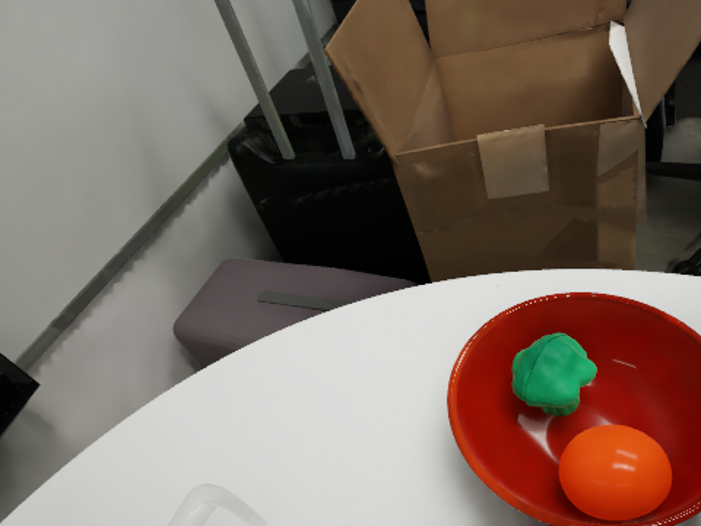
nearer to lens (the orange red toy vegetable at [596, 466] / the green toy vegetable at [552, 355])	orange red toy vegetable
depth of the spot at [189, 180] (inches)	43.6
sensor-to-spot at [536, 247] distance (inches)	25.7
